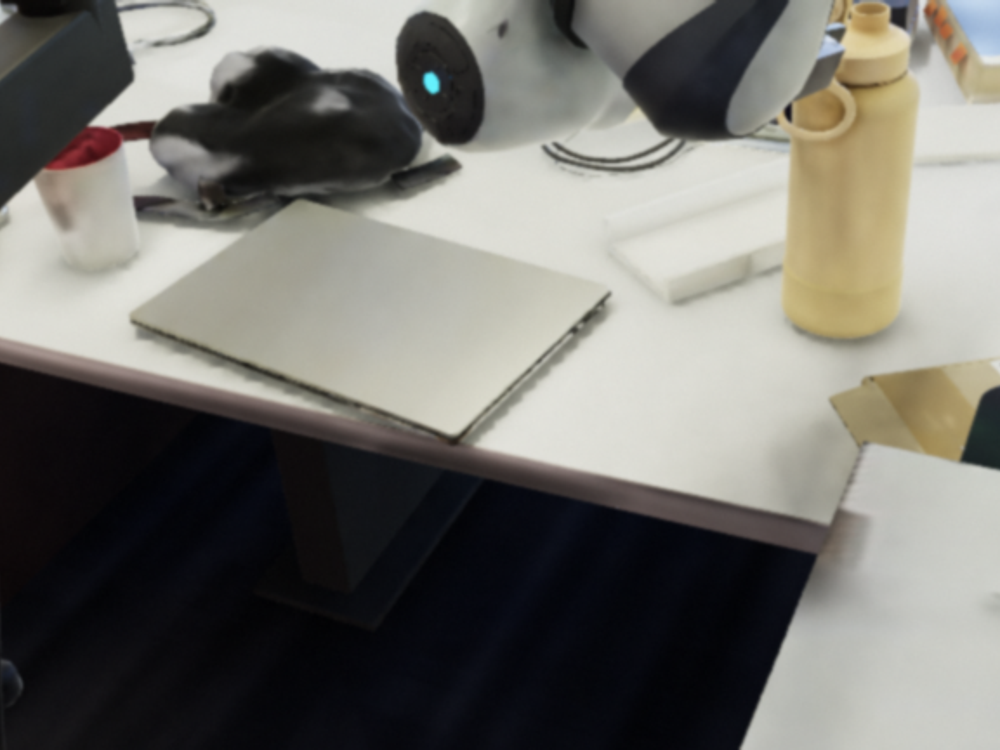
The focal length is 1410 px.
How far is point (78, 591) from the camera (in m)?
2.049
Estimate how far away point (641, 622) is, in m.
1.903
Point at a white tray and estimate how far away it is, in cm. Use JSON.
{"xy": [731, 207], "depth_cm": 127.2}
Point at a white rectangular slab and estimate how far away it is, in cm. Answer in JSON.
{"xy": [985, 136], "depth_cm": 133.9}
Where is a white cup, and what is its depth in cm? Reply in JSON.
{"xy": [99, 238], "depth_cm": 127.5}
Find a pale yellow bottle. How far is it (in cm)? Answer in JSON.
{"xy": [848, 254], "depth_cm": 105.8}
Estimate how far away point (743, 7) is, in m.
0.622
